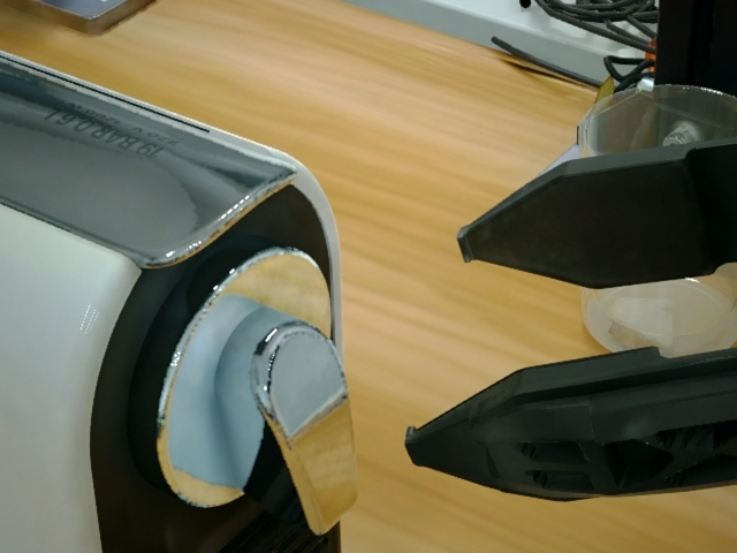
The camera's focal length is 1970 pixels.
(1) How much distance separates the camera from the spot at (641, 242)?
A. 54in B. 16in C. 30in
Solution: B. 16in
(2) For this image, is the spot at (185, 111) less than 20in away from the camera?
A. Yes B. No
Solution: B. No
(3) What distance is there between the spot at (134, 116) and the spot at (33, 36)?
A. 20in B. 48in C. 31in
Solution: A. 20in
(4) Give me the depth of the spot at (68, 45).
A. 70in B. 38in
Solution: B. 38in
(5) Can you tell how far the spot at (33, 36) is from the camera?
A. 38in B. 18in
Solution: A. 38in
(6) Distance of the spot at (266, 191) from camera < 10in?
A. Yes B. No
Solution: B. No
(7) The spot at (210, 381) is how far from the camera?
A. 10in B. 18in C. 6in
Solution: B. 18in
